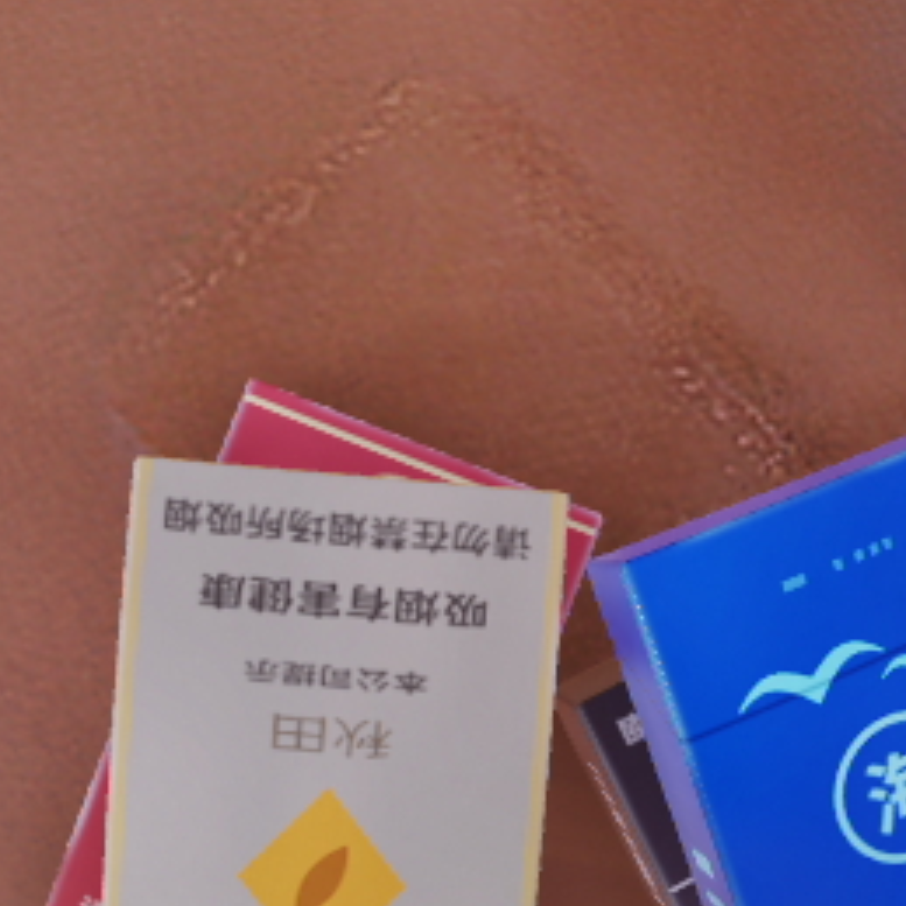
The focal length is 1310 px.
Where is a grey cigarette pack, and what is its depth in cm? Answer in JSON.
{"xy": [358, 893], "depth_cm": 15.6}
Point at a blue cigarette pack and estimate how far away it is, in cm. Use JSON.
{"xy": [876, 792], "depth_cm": 16.3}
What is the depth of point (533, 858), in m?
0.16
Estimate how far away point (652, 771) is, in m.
0.18
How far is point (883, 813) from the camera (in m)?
0.16
